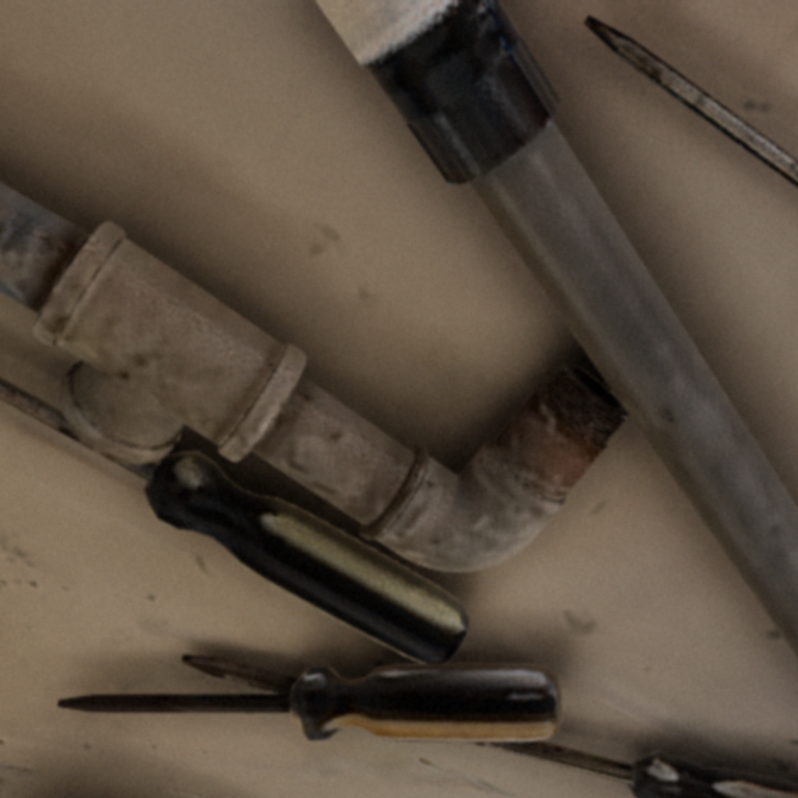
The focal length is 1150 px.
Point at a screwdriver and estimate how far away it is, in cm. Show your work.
Pixel: (379, 598)
Edge pixels: (264, 580), (303, 509)
Size in pixels = sqrt((303 - 264)**2 + (580 - 509)**2) = 81 px
Real size ~ 2.1 cm
Depth = focal length * real size / size in pixels = 1150 * 2.1 / 81 = 29.8 cm
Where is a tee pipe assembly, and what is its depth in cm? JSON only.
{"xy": [179, 355], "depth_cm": 25.5}
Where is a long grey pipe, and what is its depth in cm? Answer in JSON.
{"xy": [472, 134], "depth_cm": 22.7}
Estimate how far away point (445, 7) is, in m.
0.214
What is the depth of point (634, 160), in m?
0.257
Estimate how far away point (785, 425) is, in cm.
29.5
